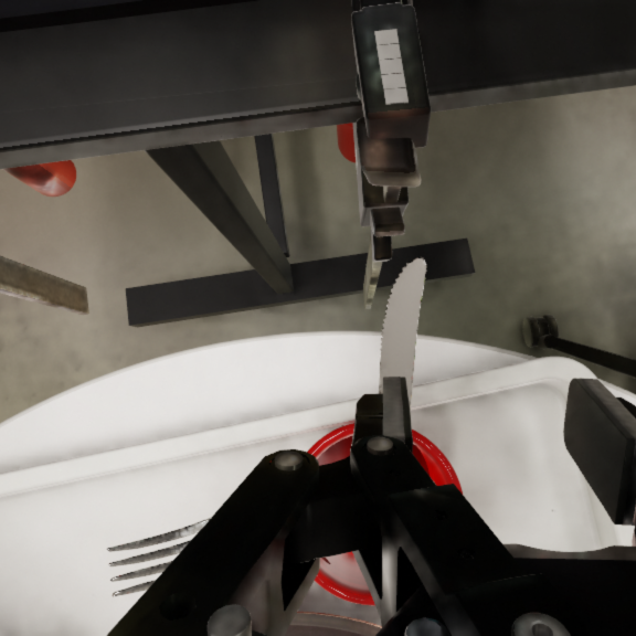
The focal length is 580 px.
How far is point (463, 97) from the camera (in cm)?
20.0
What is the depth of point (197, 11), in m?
0.192
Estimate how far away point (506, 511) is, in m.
0.373
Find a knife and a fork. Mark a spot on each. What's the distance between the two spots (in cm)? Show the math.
Knife: at (412, 289), depth ≈ 24.3 cm
Fork: at (136, 543), depth ≈ 24.4 cm
Gap in the image plane ≈ 15.7 cm
Depth gap = 24.4 - 24.3 = 0.1 cm
Distance = sqrt(gap in the image plane^2 + depth gap^2) = sqrt(15.7^2 + 0.1^2) = 15.7 cm
